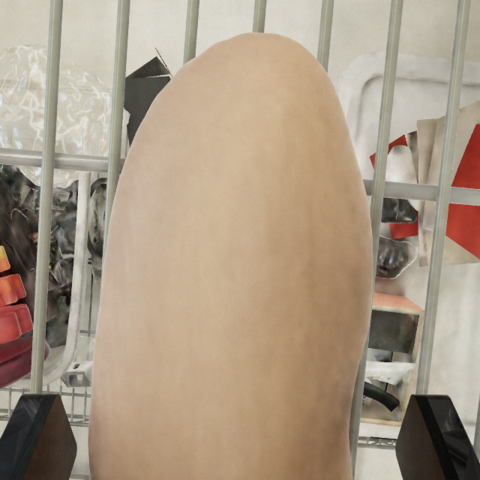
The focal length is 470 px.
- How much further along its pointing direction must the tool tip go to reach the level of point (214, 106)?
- 1.2 cm
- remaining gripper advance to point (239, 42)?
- 2.2 cm
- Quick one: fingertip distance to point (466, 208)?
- 30.7 cm
